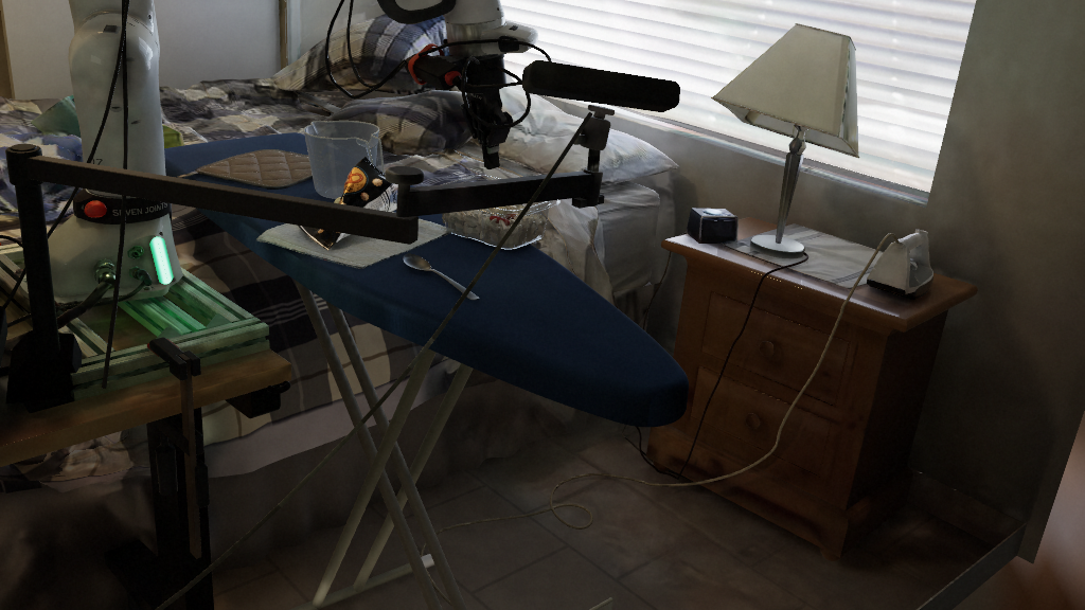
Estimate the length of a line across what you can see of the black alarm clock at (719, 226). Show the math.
True size ≈ 12.6 cm
Opposite edges: (687, 226), (738, 226)
Size in pixels = 738 - 687 = 51 px
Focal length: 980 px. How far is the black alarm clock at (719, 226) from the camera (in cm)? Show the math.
Distance = focal length · true size / size in pixels = 980 · 12.6 / 51 = 242.1 cm
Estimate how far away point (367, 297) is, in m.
1.383
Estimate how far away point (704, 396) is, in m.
2.538
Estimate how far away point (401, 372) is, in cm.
226.3
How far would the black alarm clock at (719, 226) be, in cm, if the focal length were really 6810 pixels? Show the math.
Distance = focal length · true size / size in pixels = 6810 · 12.6 / 51 = 1682.5 cm
